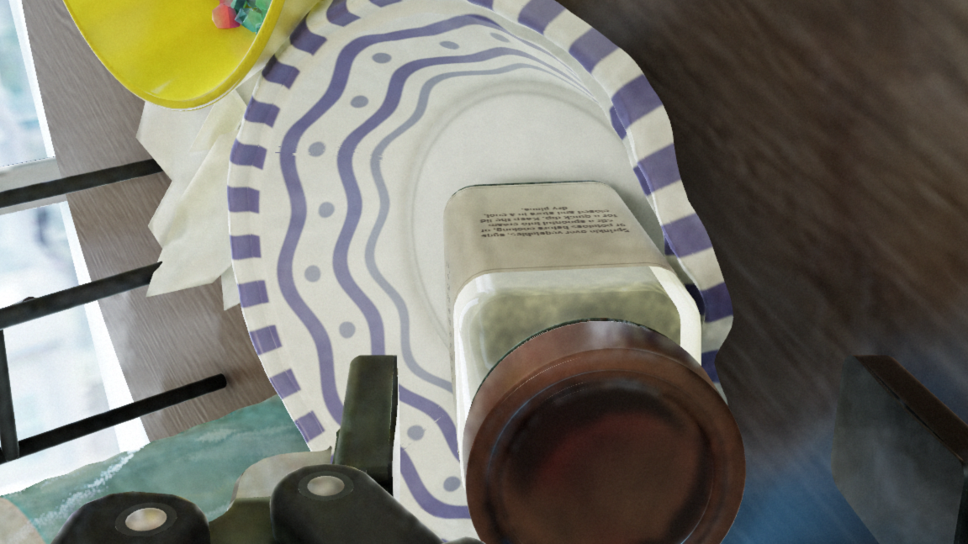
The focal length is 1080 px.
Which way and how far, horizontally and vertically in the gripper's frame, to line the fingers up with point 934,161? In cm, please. 7 cm to the right / 3 cm up
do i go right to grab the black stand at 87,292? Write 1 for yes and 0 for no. 0
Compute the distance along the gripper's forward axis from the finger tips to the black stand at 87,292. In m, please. 0.18 m
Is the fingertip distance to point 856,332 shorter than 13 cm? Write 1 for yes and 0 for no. 1
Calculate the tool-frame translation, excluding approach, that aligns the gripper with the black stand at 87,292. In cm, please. 14 cm to the left / 5 cm down
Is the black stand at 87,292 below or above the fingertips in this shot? above
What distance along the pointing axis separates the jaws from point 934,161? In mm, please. 36 mm
